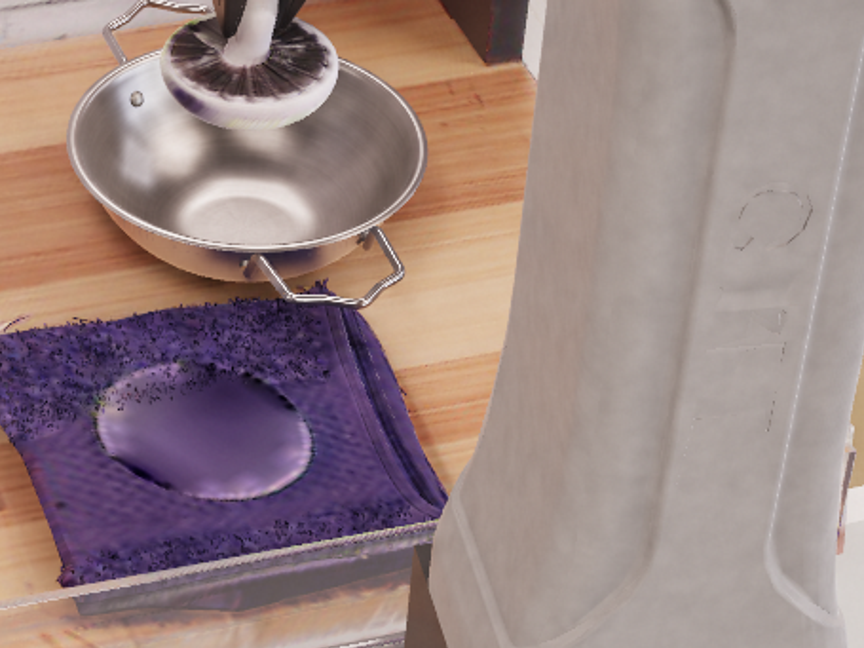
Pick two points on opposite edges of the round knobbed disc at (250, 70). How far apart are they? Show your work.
Physical size ≈ 2.8 cm
Opposite edges: (237, 29), (270, 129)
Size in pixels = √((270 − 237)² + (129 − 29)²) = 105 px
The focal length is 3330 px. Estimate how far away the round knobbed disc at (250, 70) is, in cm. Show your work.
Distance from the camera = focal length × physical size ÷ size in pixels = 3330 × 2.8 ÷ 105 = 88.8 cm
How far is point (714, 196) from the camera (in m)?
0.49
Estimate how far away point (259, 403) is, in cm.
86.0
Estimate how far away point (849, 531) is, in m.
0.88
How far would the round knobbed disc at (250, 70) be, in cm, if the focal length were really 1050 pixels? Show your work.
Distance from the camera = focal length × physical size ÷ size in pixels = 1050 × 2.8 ÷ 105 = 28.0 cm
